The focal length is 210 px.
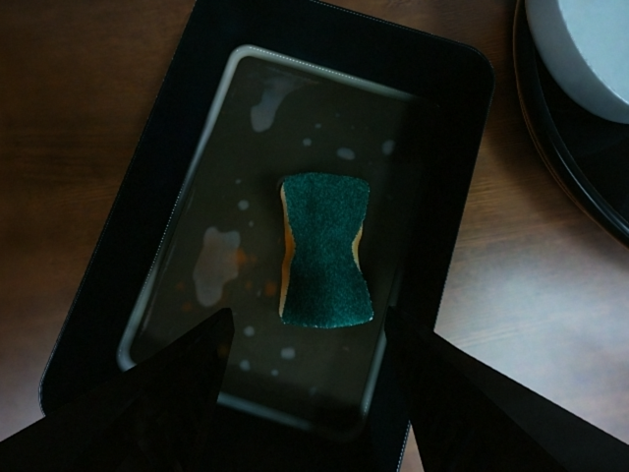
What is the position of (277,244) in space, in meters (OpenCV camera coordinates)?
(-0.026, 0.006, 0.147)

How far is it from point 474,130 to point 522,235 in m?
0.098

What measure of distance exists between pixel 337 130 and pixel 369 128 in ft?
0.078

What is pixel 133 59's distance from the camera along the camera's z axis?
6.59 inches

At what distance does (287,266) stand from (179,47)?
0.470 feet

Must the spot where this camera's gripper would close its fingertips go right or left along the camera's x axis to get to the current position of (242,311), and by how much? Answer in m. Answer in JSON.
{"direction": "left", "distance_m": 0.048}

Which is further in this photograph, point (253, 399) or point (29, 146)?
point (29, 146)

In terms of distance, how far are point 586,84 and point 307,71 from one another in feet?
0.607

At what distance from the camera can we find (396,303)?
142mm

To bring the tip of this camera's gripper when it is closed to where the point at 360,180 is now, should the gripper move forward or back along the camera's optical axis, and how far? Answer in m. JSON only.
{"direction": "forward", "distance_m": 0.035}

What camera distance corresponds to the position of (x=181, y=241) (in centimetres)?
14.6

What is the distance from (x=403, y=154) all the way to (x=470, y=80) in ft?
0.185

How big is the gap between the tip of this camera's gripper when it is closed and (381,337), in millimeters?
74

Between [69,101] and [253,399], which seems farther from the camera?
[69,101]

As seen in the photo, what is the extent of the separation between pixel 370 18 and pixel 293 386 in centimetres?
23.6

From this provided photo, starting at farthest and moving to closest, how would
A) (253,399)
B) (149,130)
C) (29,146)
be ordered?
(29,146) > (253,399) > (149,130)

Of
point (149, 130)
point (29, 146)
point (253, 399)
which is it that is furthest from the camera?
point (29, 146)

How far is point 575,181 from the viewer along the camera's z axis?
139 mm

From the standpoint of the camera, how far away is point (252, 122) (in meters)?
0.154

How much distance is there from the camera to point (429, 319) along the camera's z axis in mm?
111

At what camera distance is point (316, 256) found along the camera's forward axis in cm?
12.8

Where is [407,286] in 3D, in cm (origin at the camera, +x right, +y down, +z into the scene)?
(6.2, 3.4, 13.7)

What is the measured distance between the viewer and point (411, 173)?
15.3 centimetres

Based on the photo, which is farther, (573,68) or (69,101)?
(69,101)

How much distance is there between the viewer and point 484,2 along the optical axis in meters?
0.177

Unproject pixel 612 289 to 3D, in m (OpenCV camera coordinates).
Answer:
(0.227, 0.041, 0.157)

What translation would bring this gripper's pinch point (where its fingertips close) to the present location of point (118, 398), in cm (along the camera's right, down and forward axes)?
(-3.7, -0.6, -5.3)
